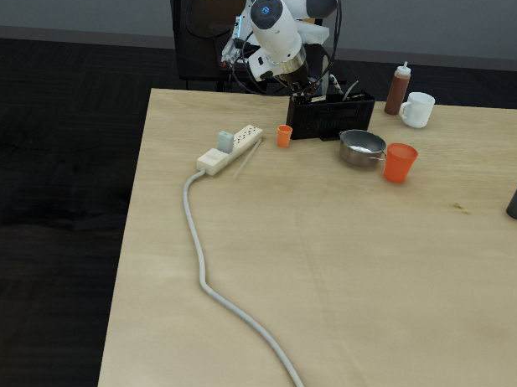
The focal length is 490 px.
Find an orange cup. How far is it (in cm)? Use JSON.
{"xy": [401, 162], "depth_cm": 121.0}
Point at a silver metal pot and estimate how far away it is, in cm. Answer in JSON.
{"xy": [363, 148], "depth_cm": 138.2}
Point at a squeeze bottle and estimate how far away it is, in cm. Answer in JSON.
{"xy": [397, 98], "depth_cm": 155.7}
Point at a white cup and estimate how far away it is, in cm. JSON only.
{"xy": [424, 104], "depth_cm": 148.0}
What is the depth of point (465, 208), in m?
1.190
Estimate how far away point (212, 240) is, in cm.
101.3
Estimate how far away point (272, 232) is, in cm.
105.2
